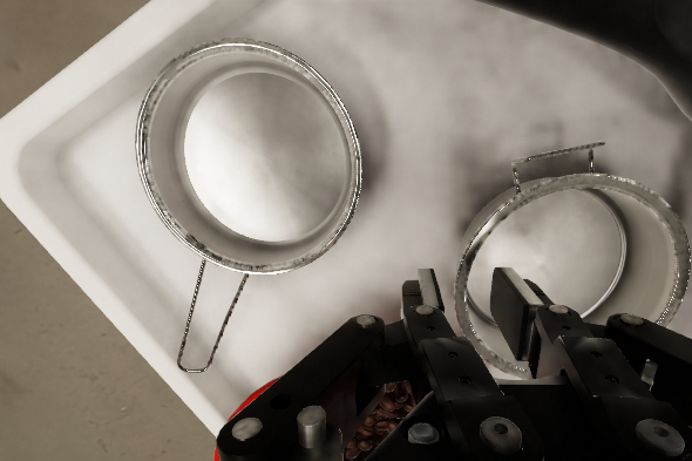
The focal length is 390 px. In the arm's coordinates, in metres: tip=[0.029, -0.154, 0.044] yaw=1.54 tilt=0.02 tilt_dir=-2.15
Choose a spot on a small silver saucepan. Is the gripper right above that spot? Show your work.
Small silver saucepan: at (226, 126)
Where the gripper would land: (457, 283)
Offset right in the image ≈ -0.107 m
Offset up in the image ≈ 0.067 m
Image right, in the arm's axes = (cos(yaw), sin(yaw)) = (cos(1.54), sin(1.54)) = (0.031, 1.000)
Image up, in the arm's axes = (-sin(yaw), cos(yaw)) = (-1.000, 0.031)
Move = offset right · image right + offset up · image up = -0.107 · (0.031, 1.000) + 0.067 · (-1.000, 0.031) = (-0.070, -0.105) m
Goal = tip + move = (0.029, -0.154) + (-0.070, -0.105) = (-0.041, -0.259) m
Length of the move = √((-0.070)² + (-0.105)²) = 0.126 m
Lined up (within 0.02 m)? 0.126 ≥ 0.02, so no
